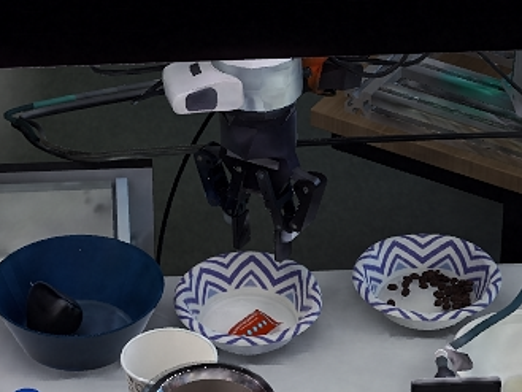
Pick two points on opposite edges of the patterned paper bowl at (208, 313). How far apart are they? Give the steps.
Real size ≈ 14.7 cm
Edges: (177, 314), (320, 290)
Size in pixels = √((320 - 177)² + (314 - 290)²) = 145 px
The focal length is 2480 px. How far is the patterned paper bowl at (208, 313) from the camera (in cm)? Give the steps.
Distance = focal length × real size / size in pixels = 2480 × 14.7 / 145 = 251.4 cm
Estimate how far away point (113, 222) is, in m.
2.897
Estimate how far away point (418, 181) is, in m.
4.291
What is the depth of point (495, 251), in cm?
411.9
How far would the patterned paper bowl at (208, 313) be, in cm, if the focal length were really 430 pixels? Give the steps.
Distance = focal length × real size / size in pixels = 430 × 14.7 / 145 = 43.6 cm
